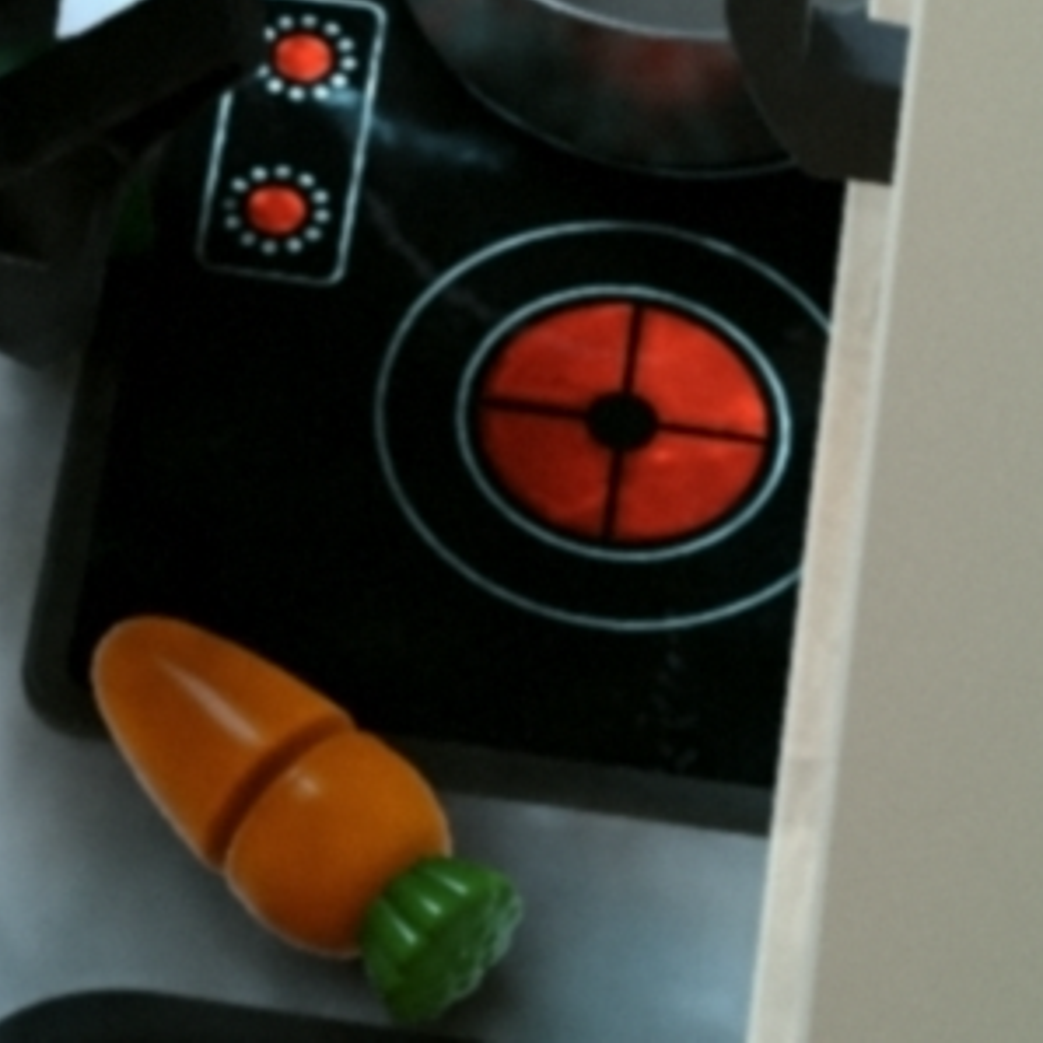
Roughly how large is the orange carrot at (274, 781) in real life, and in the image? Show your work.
Actual span ≈ 9.2 cm
Edge pixels: (119, 626), (475, 982)
Span in the image = √((475 − 119)² + (982 − 626)²) = 503 px
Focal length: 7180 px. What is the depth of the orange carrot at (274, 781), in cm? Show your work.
Depth = focal length × actual span / span in the image = 7180 × 9.2 / 503 = 131.3 cm
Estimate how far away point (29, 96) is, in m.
1.252
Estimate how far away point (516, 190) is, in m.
1.366
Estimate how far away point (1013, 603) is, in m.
0.834
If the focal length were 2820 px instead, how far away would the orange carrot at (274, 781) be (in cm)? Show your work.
Depth = focal length × actual span / span in the image = 2820 × 9.2 / 503 = 51.6 cm
